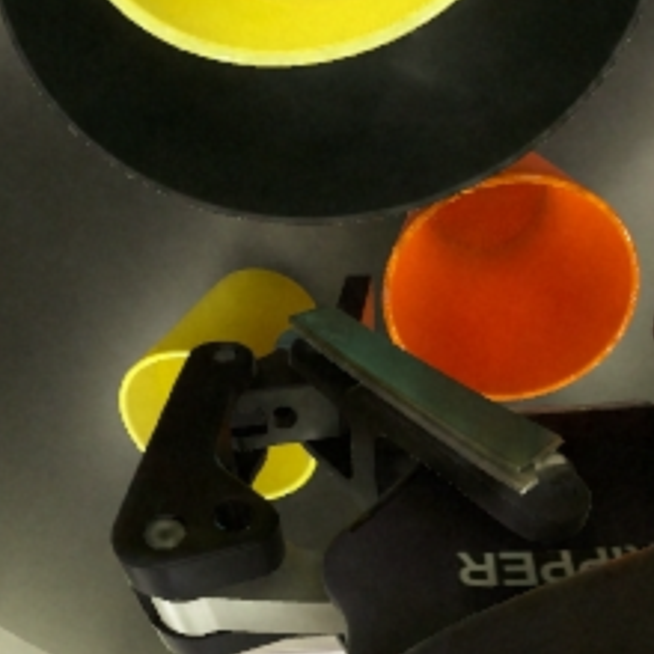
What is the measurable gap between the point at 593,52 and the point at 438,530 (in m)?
0.111

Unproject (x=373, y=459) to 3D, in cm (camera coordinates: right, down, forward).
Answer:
(0.7, 2.3, 9.7)

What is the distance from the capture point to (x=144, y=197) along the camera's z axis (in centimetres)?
25.0

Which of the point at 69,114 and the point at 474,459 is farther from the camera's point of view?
the point at 69,114

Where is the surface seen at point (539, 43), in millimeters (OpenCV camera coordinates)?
(57, -76, 129)

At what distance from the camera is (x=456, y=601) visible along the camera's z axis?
6.3 centimetres

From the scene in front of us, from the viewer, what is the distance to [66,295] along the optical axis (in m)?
0.293

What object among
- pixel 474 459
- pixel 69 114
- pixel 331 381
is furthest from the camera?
pixel 69 114

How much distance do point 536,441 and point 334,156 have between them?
10.7 centimetres

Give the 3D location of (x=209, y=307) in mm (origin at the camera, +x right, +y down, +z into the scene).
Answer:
(-46, -6, 218)

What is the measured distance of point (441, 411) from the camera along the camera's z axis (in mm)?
80

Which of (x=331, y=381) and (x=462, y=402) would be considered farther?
(x=331, y=381)

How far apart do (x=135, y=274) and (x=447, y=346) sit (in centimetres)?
16.7

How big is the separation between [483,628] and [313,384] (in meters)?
0.071

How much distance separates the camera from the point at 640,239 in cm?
22.3

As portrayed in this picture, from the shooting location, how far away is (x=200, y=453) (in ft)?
0.284

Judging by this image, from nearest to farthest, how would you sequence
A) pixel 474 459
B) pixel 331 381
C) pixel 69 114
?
pixel 474 459 → pixel 331 381 → pixel 69 114

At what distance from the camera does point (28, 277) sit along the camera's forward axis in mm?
292

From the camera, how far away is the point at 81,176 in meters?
0.250

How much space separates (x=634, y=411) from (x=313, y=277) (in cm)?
18.4

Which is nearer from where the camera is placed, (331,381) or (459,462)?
(459,462)

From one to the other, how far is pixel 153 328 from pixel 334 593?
0.246 m

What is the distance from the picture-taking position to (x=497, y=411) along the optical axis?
0.258 ft
